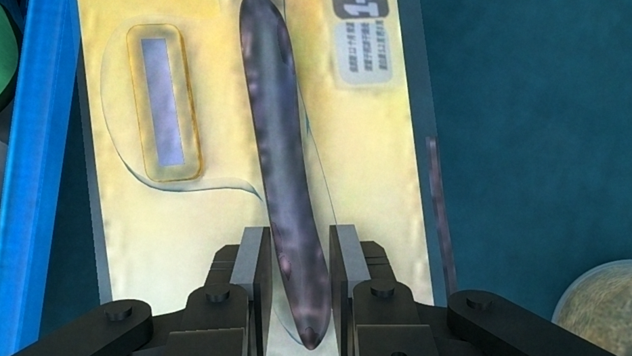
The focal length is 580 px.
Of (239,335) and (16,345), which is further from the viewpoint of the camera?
(16,345)

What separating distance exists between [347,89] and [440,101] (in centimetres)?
17.5

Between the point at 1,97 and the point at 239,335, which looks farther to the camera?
the point at 1,97

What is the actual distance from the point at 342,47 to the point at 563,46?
21.4 centimetres

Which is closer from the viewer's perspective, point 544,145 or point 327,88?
point 327,88

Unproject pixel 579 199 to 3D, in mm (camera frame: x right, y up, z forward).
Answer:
(150, -12, 327)

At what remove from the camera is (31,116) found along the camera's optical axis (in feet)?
0.75

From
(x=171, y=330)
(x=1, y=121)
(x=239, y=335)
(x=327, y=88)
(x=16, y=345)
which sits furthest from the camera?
(x=1, y=121)

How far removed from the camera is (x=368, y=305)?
11.1cm

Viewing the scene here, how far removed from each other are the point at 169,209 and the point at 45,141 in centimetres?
9.0

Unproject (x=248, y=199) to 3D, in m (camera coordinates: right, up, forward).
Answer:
(-0.019, -0.006, 0.168)

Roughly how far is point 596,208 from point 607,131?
0.145ft

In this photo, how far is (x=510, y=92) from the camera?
0.33 m

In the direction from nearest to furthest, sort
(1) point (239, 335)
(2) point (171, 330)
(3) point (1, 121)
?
1. (1) point (239, 335)
2. (2) point (171, 330)
3. (3) point (1, 121)

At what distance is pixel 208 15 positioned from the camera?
171 millimetres

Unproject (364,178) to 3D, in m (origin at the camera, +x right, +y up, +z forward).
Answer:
(0.014, 0.000, 0.167)

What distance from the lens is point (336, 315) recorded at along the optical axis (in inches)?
5.41

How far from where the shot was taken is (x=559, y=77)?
33.1 cm

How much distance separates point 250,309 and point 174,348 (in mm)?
32

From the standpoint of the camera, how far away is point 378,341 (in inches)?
3.56

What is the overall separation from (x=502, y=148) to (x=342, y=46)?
189mm

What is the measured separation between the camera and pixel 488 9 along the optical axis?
0.33 m

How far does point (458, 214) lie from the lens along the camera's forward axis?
0.33m
